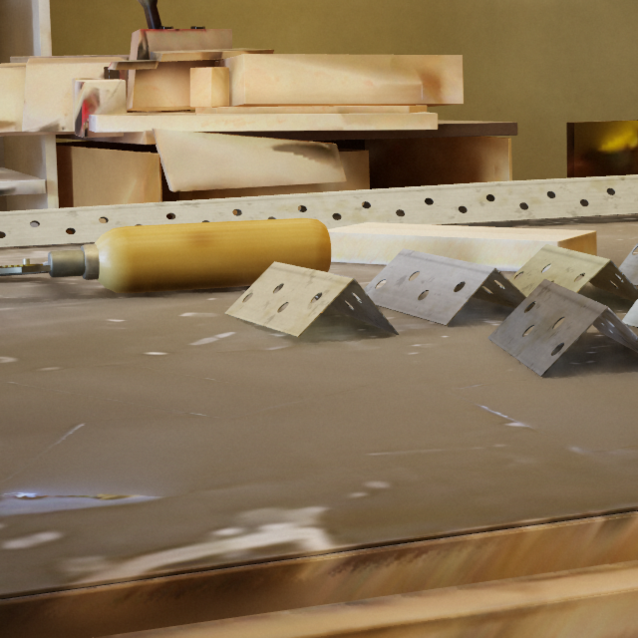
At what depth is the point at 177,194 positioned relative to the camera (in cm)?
160.7

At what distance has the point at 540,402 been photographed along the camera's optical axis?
0.476m

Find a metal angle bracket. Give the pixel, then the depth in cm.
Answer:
[436,270], 65.9 cm

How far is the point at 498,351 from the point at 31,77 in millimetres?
1189

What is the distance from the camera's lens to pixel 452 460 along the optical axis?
408 millimetres

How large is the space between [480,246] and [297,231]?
0.101 metres

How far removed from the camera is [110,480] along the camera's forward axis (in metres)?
0.394

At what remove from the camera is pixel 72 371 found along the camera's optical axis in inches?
21.24

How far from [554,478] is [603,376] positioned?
5.20 inches

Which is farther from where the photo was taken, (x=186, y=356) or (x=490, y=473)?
(x=186, y=356)

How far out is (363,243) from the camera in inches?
32.05

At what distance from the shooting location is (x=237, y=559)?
0.328 m

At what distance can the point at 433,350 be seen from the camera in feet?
1.857

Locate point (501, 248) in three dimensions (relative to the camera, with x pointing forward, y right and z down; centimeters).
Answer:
(77.4, 8.9, -3.4)

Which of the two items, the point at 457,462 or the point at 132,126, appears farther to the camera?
the point at 132,126

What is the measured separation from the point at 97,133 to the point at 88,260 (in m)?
0.923

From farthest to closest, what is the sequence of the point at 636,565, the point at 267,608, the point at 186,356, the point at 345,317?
1. the point at 345,317
2. the point at 186,356
3. the point at 636,565
4. the point at 267,608

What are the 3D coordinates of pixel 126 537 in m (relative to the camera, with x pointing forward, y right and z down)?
(0.345, -0.042, 0.047)
